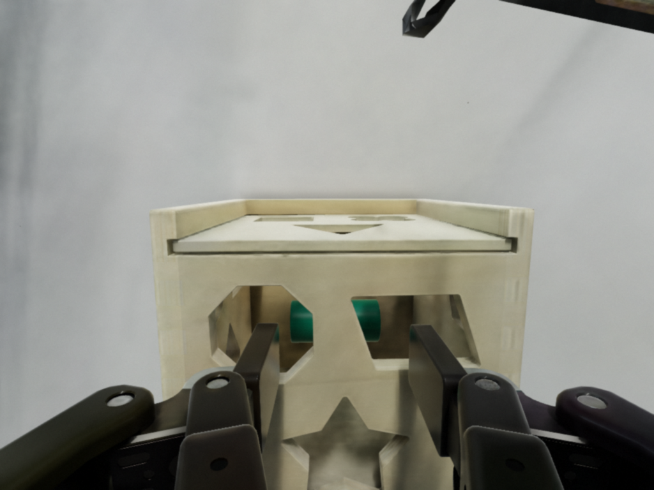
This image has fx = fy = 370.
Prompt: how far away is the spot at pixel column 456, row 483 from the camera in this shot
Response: Around 83 millimetres.

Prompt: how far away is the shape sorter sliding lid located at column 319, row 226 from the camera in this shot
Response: Around 196 millimetres.

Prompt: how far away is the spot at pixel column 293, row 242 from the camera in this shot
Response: Around 137 millimetres.

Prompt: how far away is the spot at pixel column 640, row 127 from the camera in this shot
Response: Around 271 millimetres.

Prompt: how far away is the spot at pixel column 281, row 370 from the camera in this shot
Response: Around 276 millimetres.

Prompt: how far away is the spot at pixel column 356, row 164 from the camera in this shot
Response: Around 269 millimetres.

